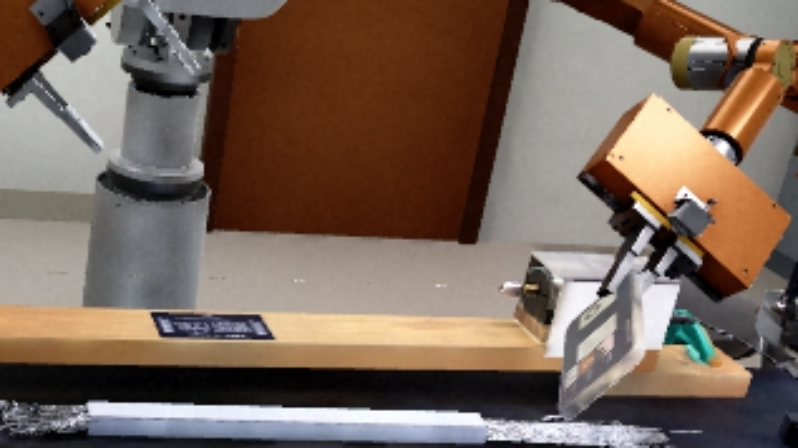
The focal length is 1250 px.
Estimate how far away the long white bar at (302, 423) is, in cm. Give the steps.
Actual size: about 33.1 cm
Opposite edges: (88, 418), (487, 429)
Size in pixels = sqrt((487 - 88)^2 + (429 - 418)^2) = 399 px
Depth = focal length * actual size / size in pixels = 1250 * 33.1 / 399 = 103.7 cm
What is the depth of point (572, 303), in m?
1.12
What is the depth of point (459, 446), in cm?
103.6
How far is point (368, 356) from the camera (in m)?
1.09
